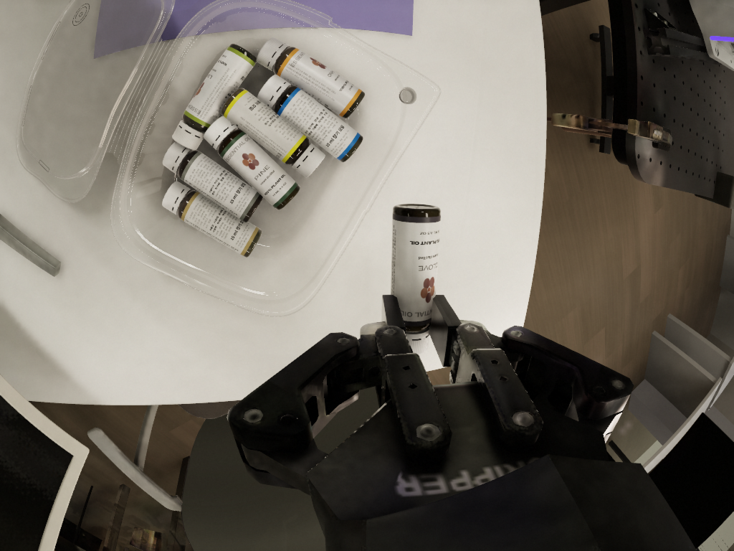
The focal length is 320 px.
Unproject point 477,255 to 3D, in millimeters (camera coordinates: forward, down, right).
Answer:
(291, -19, 104)

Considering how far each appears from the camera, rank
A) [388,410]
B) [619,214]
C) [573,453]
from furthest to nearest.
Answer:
[619,214], [388,410], [573,453]

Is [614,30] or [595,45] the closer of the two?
[614,30]

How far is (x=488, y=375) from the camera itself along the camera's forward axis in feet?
0.294

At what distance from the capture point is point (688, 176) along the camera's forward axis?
0.911 feet

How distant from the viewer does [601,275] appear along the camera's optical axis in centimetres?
136.9

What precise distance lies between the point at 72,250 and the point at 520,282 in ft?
1.452

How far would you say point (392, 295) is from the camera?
0.540 ft

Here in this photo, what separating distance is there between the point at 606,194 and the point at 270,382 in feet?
5.344

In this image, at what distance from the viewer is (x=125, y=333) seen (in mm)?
249

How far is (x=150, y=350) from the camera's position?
0.261 meters

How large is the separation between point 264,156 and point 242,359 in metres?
0.187

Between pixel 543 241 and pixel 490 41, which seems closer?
pixel 490 41

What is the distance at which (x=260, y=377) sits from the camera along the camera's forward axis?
0.297m

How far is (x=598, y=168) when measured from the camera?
111.8cm

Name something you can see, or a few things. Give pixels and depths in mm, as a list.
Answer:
- bottle (413, 262): 152 mm

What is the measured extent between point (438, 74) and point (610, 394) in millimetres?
243

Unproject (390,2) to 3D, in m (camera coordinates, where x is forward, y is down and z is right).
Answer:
(0.185, -0.209, 0.018)
